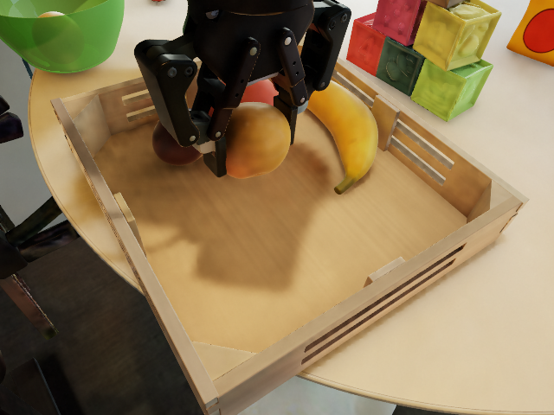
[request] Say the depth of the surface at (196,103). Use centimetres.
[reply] 26.9 cm
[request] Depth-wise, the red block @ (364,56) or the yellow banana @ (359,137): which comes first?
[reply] the yellow banana
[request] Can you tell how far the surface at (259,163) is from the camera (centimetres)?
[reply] 29.3 cm
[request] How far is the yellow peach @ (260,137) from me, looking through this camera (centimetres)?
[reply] 28.4 cm
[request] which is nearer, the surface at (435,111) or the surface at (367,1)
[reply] the surface at (435,111)
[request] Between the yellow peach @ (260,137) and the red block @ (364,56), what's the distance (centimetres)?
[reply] 30.8 cm
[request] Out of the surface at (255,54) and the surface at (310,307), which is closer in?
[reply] the surface at (255,54)
